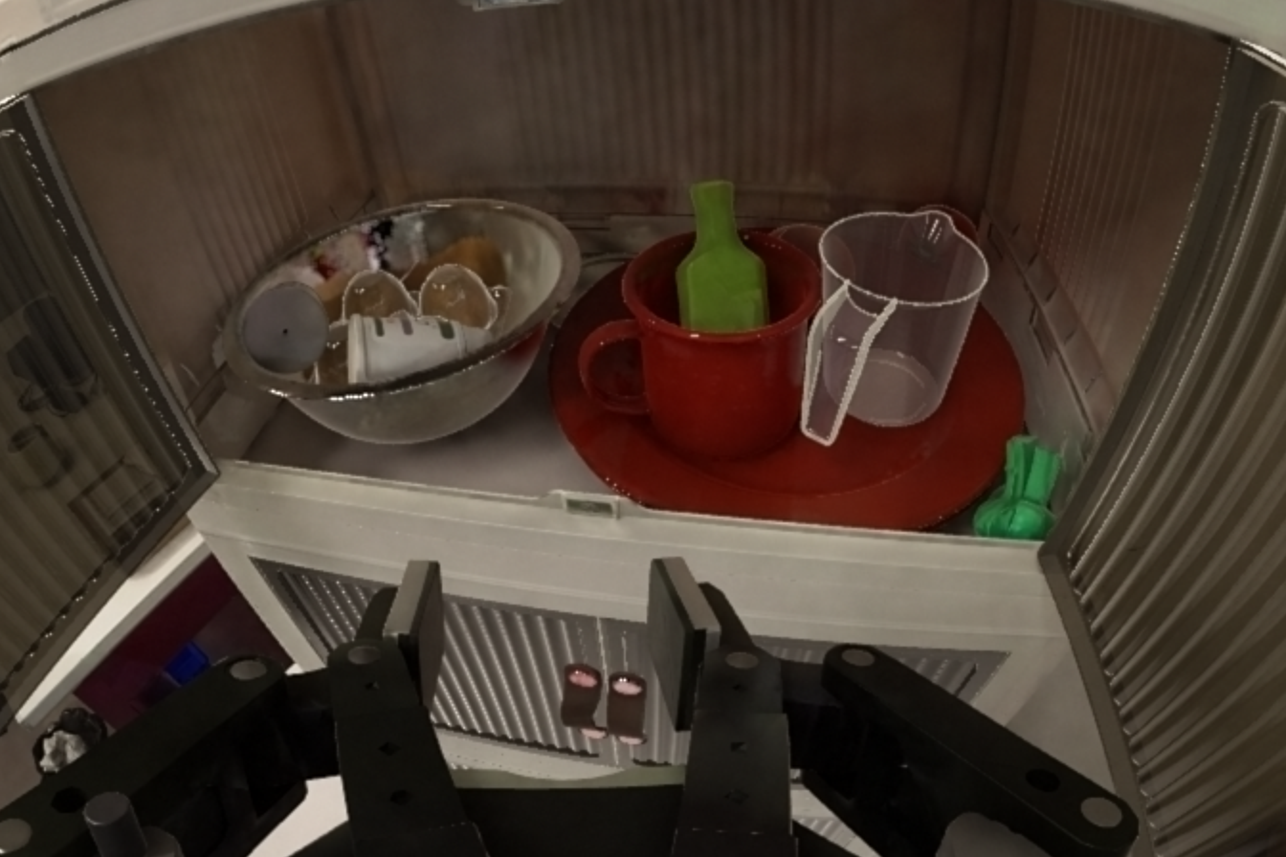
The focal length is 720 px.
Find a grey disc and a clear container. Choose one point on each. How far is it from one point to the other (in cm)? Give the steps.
Grey disc: at (293, 314), depth ≈ 34.4 cm
Clear container: at (865, 324), depth ≈ 28.7 cm
Difference across the image ≈ 26.3 cm
Depth difference = 34.4 - 28.7 = 5.7 cm
Distance = √(difference across the image² + depth difference²) = √(26.3² + 5.7²) = 26.9 cm
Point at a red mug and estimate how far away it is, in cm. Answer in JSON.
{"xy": [756, 385], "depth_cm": 30.6}
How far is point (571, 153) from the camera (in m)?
0.476
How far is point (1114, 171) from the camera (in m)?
0.232
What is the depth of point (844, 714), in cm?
9.7
